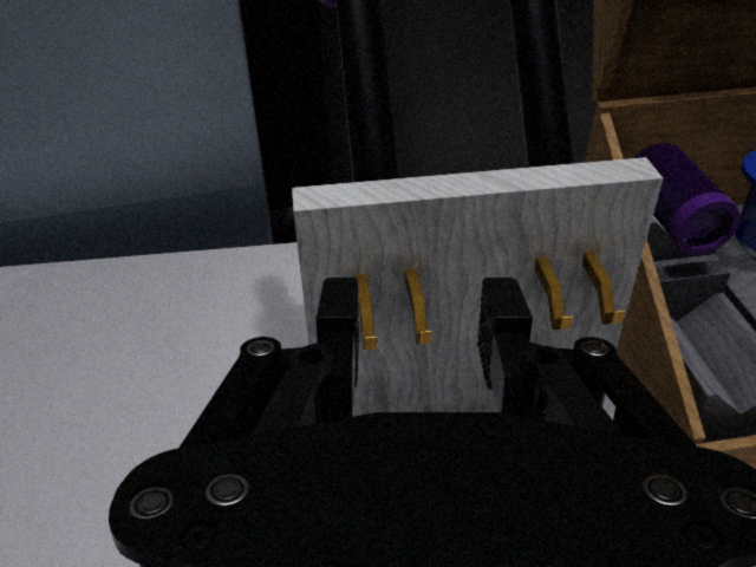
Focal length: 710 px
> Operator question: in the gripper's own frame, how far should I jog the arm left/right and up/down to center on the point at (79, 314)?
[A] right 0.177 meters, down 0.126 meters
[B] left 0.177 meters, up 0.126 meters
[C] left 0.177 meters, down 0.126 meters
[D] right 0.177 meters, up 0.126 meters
[C]
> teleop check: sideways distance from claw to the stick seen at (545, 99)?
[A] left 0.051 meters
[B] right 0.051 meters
[B]
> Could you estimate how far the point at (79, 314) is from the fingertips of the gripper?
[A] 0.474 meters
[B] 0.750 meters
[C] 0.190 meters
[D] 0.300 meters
[D]
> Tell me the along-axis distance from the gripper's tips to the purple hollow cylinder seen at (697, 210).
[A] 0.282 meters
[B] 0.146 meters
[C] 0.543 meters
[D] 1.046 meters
[B]
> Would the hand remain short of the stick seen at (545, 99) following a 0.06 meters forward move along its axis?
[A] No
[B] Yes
[B]
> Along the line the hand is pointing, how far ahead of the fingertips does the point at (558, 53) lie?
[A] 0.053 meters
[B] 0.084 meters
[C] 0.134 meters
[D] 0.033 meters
[C]
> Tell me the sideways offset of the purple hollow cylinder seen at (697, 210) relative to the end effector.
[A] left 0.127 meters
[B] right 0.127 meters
[B]
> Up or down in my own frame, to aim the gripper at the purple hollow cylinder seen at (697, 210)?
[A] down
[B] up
[A]
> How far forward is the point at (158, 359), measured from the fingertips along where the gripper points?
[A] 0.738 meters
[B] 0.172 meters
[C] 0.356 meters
[B]
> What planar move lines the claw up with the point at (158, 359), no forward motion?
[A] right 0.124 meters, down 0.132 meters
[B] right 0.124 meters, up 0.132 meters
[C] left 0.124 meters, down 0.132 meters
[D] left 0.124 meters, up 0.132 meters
[C]
